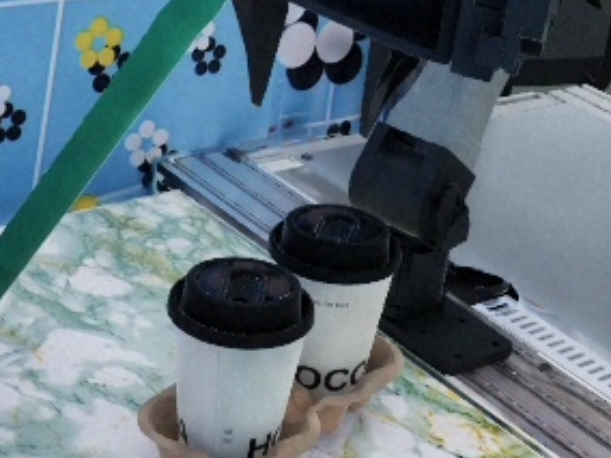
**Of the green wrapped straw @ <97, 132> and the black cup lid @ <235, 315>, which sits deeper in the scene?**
The black cup lid.

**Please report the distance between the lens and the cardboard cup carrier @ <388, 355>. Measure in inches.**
39.9 in.

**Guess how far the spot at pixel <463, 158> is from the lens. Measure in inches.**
42.6 in.

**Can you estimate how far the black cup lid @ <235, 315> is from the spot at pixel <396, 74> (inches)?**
7.9 in.

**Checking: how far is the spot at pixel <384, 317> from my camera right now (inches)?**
44.4 in.

